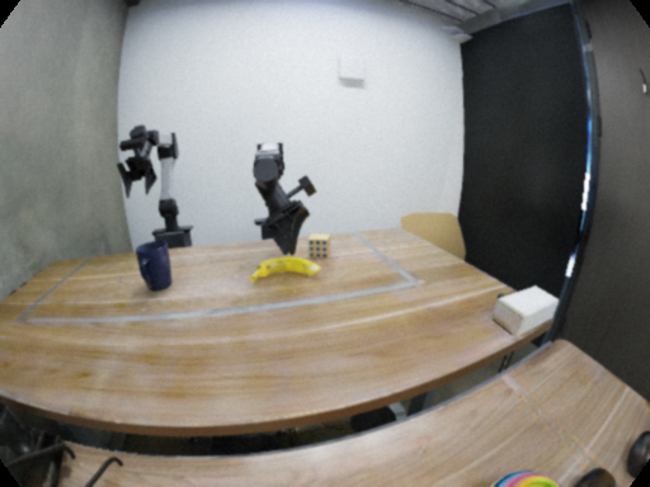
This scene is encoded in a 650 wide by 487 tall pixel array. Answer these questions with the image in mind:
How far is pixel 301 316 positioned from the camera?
483 millimetres

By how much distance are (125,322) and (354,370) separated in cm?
45.3

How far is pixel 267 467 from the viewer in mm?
231

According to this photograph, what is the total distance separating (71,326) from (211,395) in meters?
0.40

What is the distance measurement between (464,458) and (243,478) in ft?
0.86

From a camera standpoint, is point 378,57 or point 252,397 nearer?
point 252,397

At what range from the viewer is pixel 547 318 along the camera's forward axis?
0.39 metres

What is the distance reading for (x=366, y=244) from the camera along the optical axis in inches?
34.59

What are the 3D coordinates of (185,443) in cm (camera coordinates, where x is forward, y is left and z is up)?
(88.6, 64.5, -92.8)

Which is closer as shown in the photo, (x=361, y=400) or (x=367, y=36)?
(x=361, y=400)

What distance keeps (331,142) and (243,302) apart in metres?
1.43

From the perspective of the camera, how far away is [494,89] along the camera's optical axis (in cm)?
150.8

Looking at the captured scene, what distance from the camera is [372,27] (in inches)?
58.66

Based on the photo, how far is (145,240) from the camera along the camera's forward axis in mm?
1538

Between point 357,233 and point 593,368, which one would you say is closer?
point 593,368

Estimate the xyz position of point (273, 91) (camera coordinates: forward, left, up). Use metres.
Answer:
(1.494, 0.325, 0.959)

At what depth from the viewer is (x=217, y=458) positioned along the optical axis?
234mm
